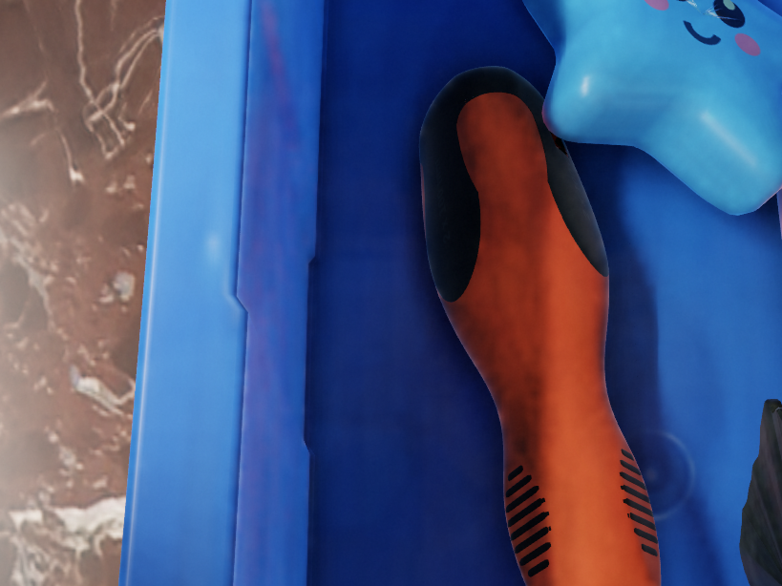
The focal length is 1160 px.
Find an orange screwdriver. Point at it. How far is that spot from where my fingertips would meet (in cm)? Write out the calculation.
Where the fingertips would meet: at (317, 514), depth ≈ 9.7 cm
Orange screwdriver: at (530, 280), depth ≈ 19.0 cm
Forward = object depth − fingertip depth = 19.0 − 9.7 = 9.3 cm
Right of the fingertips ≈ 3.0 cm
Down from the fingertips ≈ -1.6 cm
Total distance = √(forward² + right² + down²) = √(9.3² + 3.0² + (-1.6)²) = 9.9 cm
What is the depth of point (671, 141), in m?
0.206
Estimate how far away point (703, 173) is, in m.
0.206
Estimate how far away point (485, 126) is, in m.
0.205
